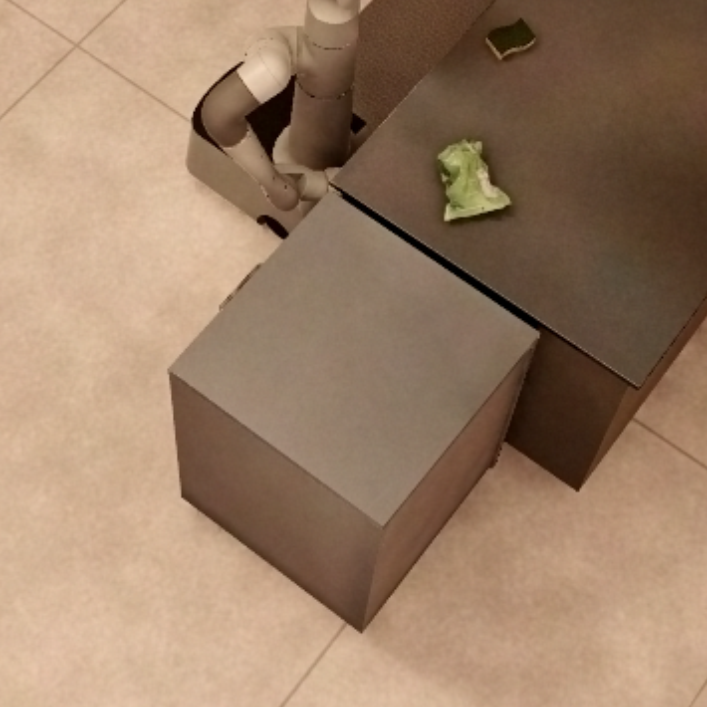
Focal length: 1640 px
**Question:** depth of the green bag @ (465, 160)
**Answer:** 3.91 meters

**Question:** what depth is the point at (548, 232) at
**Answer:** 3.91 meters

**Question:** How far are the green bag @ (465, 160) and the point at (630, 331) from each other?
**Answer:** 0.56 meters

